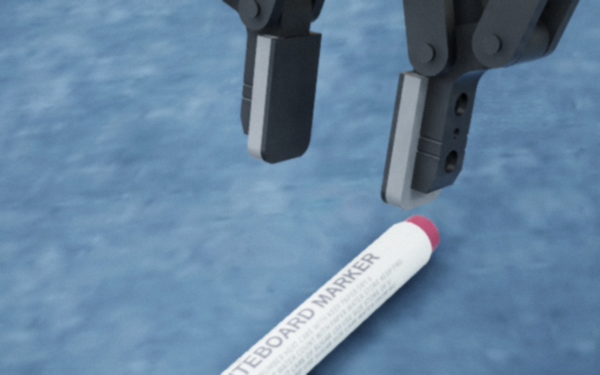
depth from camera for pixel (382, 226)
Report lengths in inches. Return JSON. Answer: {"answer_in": 15.9}
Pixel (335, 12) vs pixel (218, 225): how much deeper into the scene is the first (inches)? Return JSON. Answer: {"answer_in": 5.6}
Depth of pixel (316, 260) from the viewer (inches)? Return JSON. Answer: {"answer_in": 15.4}
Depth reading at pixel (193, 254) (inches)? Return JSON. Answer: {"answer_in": 15.6}
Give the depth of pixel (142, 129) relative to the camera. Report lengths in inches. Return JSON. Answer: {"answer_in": 18.5}
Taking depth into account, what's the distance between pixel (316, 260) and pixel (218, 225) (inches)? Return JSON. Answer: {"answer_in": 1.6}
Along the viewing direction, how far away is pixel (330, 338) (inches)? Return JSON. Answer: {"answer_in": 13.4}
